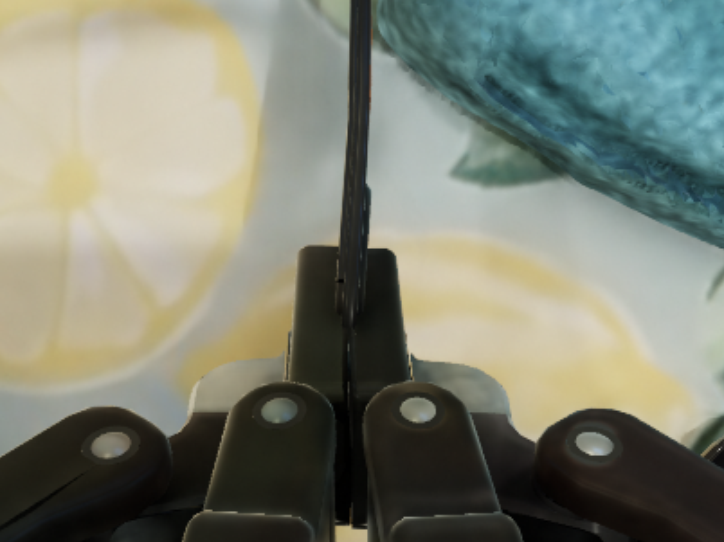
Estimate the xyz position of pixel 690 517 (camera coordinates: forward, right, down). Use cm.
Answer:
(12.1, 3.2, 2.4)

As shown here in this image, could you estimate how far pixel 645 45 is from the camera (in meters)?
0.194

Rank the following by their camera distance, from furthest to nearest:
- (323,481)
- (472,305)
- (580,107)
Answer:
1. (472,305)
2. (580,107)
3. (323,481)

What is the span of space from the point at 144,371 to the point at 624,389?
8.9 cm

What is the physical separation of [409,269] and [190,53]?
0.057m

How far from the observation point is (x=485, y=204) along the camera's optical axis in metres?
0.226

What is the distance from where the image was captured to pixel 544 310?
0.227 m

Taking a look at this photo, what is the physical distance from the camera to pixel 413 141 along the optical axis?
0.224 m

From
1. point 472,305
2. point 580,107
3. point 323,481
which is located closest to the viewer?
point 323,481

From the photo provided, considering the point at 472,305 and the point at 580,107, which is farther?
the point at 472,305

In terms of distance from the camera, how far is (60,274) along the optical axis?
0.717 feet

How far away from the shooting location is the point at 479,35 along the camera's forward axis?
0.200m

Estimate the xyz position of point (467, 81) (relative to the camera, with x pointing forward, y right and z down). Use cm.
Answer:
(20.9, 1.8, -3.3)

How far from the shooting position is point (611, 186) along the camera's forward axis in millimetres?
217

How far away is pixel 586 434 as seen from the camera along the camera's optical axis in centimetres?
13.1

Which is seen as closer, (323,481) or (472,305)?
(323,481)

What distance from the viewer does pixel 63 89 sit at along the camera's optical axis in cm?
21.8

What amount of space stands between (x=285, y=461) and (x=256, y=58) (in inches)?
4.43

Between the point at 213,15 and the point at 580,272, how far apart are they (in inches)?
3.29

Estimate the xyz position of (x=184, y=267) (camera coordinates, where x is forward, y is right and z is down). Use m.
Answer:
(0.221, -0.033, -0.001)

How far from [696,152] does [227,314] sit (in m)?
0.087

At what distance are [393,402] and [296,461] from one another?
0.015 metres
